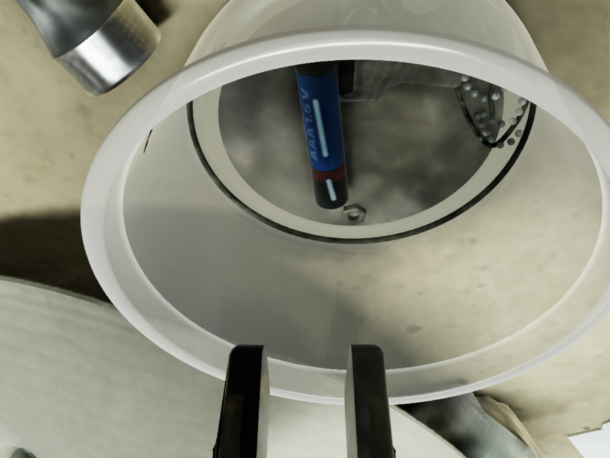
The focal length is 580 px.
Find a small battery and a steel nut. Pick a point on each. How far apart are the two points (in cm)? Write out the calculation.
Small battery: pixel (323, 141), depth ≈ 16.1 cm
Steel nut: pixel (355, 206), depth ≈ 19.0 cm
Difference in the image plane ≈ 2.0 cm
Depth difference = 19.0 − 16.1 = 2.9 cm
Total distance = √(difference in the image plane² + depth difference²) = √(2.0² + 2.9²) = 3.5 cm
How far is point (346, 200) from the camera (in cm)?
18.0
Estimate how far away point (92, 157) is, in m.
0.18
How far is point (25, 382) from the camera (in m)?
0.20
